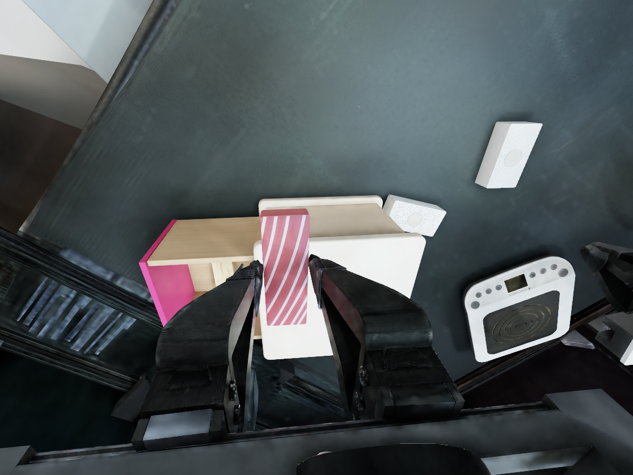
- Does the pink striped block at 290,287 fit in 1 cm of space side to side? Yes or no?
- no
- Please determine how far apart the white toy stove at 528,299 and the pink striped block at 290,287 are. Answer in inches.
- Roughly 16.9 in.
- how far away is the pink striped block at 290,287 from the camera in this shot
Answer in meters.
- Roughly 0.146 m.
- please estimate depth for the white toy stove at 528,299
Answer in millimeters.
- Roughly 383 mm from the viewpoint.
